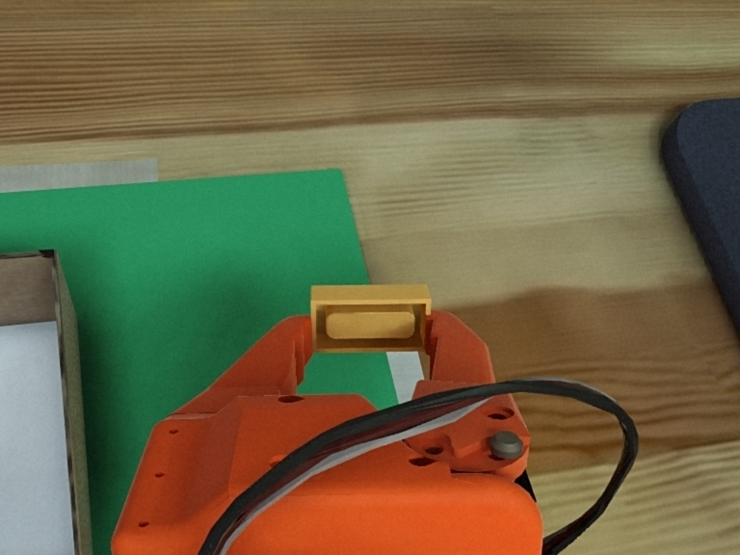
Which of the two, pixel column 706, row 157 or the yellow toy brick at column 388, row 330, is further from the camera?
pixel column 706, row 157
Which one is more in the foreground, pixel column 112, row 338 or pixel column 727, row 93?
That's pixel column 112, row 338.
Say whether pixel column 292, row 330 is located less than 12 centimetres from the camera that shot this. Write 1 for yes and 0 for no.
0
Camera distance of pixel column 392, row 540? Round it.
Close to 11 centimetres.
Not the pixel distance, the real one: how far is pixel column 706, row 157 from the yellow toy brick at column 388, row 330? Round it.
I get 25 centimetres.
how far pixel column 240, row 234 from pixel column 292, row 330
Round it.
Just about 14 centimetres.
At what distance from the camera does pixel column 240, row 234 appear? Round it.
About 32 centimetres from the camera.
